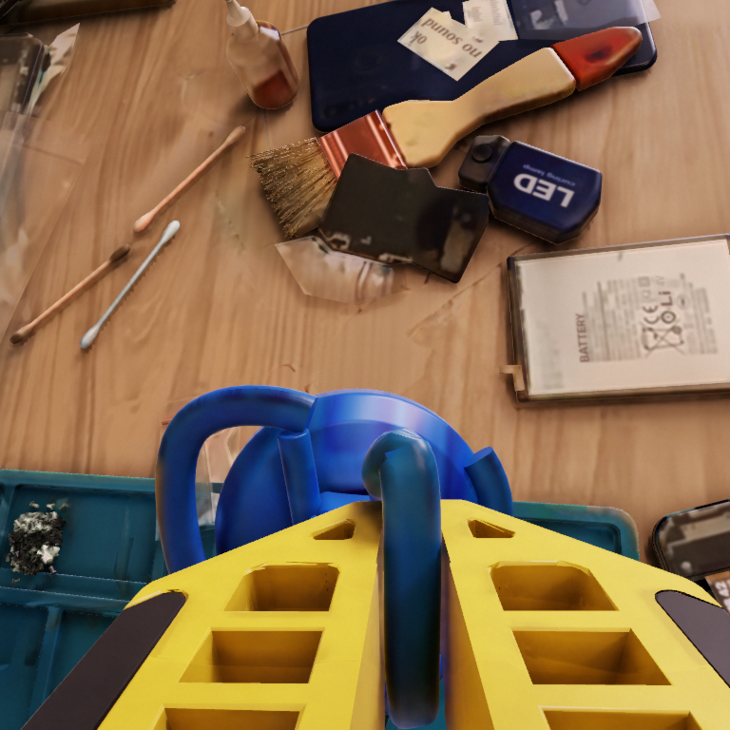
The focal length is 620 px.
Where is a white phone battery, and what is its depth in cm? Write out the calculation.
Pixel: (587, 351)
Edges: (611, 245), (619, 399)
Apparent size = √((619 − 611)² + (399 − 245)²) = 154 px
Physical size ≈ 6.1 cm
Depth = focal length × physical size / apparent size = 620 × 6.1 / 154 = 24.6 cm
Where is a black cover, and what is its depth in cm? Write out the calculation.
Pixel: (431, 233)
Edges: (330, 195), (481, 237)
Apparent size = √((481 − 330)² + (237 − 195)²) = 157 px
Physical size ≈ 6.7 cm
Depth = focal length × physical size / apparent size = 620 × 6.7 / 157 = 26.5 cm
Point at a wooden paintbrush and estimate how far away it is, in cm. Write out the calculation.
Pixel: (556, 67)
Edges: (267, 199), (617, 70)
Apparent size = √((617 − 267)² + (199 − 70)²) = 373 px
Physical size ≈ 15.9 cm
Depth = focal length × physical size / apparent size = 620 × 15.9 / 373 = 26.4 cm
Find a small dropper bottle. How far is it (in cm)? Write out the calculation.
Pixel: (269, 76)
Edges: (250, 40), (286, 105)
Apparent size = √((286 − 250)² + (105 − 40)²) = 74 px
Physical size ≈ 3.4 cm
Depth = focal length × physical size / apparent size = 620 × 3.4 / 74 = 28.5 cm
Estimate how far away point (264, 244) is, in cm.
28.3
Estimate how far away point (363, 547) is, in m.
0.08
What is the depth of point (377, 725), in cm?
7.3
